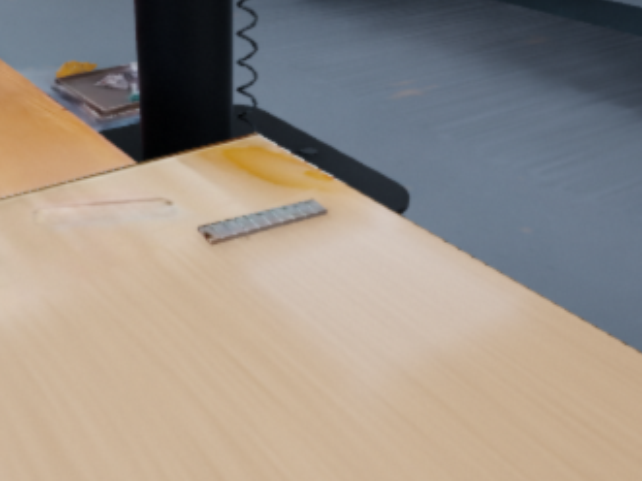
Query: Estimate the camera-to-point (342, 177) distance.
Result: 1.38 metres
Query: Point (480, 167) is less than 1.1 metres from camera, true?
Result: Nope
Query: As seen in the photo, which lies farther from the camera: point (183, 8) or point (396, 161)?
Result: Point (396, 161)
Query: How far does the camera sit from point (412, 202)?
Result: 2.19 metres
